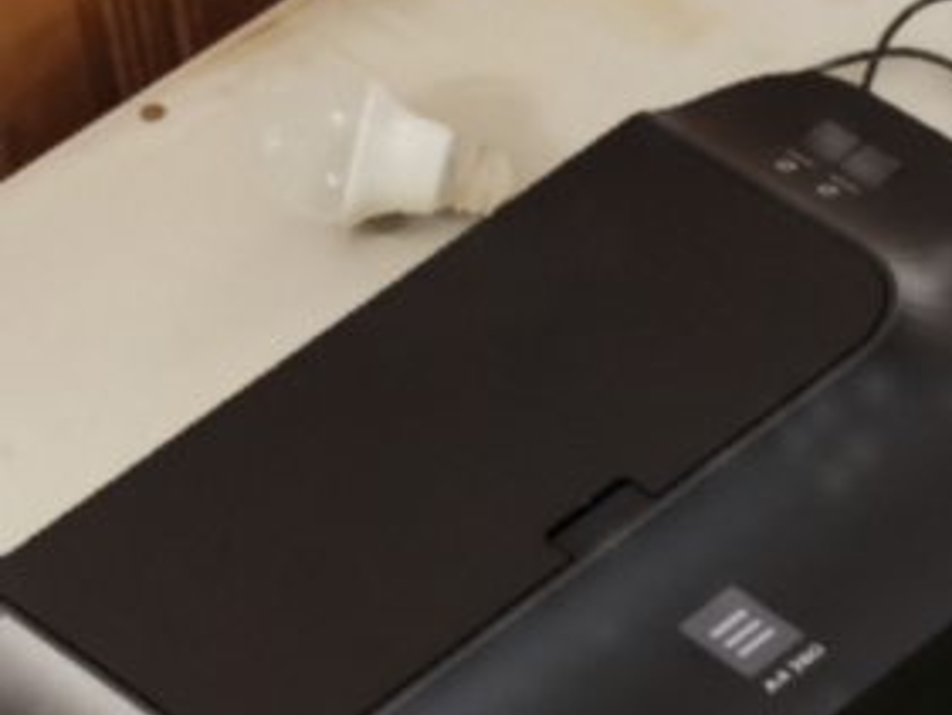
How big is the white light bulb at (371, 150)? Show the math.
Actual size ≈ 8.9 cm
Opposite edges: (254, 150), (500, 150)
Apparent size = 500 - 254 = 246 px
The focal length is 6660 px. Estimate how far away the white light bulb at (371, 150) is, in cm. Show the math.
Depth = focal length * actual size / apparent size = 6660 * 8.9 / 246 = 241.0 cm
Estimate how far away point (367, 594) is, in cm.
209.0
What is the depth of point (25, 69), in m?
2.47
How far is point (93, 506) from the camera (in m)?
2.13
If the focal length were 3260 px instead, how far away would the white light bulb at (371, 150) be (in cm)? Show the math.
Depth = focal length * actual size / apparent size = 3260 * 8.9 / 246 = 117.9 cm
